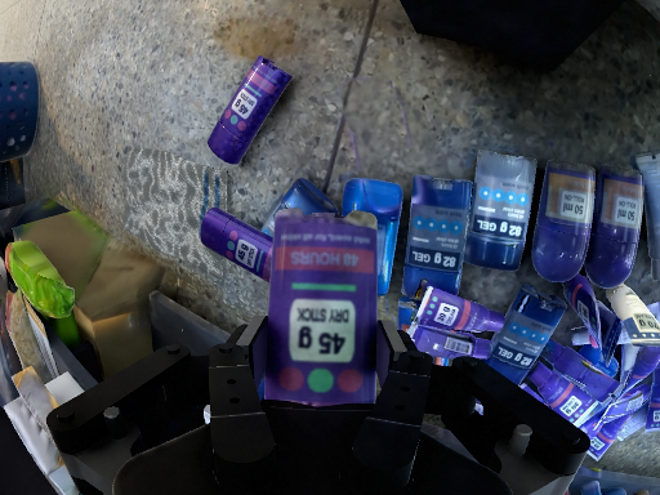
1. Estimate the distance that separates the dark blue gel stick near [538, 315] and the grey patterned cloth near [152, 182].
54.8 cm.
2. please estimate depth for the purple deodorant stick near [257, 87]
32.4 cm.
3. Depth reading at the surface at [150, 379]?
8.1 cm.
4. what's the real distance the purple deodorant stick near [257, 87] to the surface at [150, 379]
32.5 cm.
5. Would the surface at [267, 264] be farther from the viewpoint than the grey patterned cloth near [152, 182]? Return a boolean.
False
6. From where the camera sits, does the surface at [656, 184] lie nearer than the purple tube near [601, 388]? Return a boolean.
True
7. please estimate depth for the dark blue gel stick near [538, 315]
28.3 cm.
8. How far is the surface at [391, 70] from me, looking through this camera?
29.4 cm.
